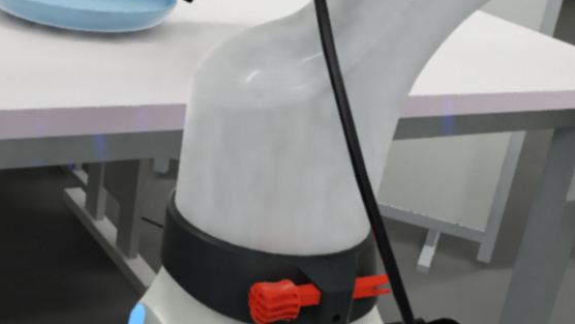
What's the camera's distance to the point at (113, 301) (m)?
1.81 m.
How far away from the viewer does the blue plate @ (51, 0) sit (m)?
0.92 m.
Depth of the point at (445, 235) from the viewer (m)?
2.40 m.
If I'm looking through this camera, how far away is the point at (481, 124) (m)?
1.00 m.
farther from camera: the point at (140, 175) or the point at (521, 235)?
The point at (521, 235).
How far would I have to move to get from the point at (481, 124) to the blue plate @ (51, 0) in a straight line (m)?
0.50 m.
